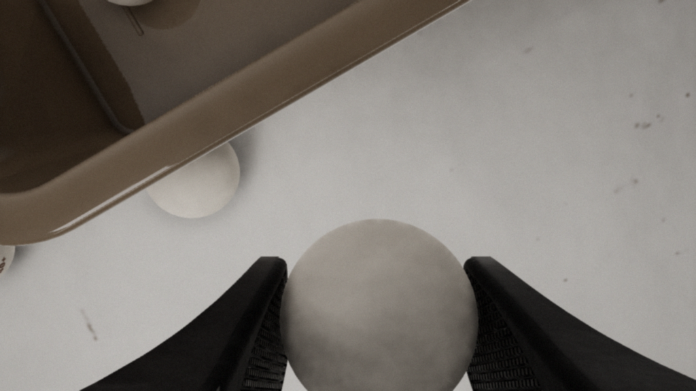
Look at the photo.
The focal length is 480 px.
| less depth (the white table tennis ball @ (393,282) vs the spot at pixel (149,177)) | the white table tennis ball @ (393,282) |
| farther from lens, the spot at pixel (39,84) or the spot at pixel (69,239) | the spot at pixel (69,239) |
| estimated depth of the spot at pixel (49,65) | 0.205 m |
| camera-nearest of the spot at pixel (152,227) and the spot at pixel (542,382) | the spot at pixel (542,382) |
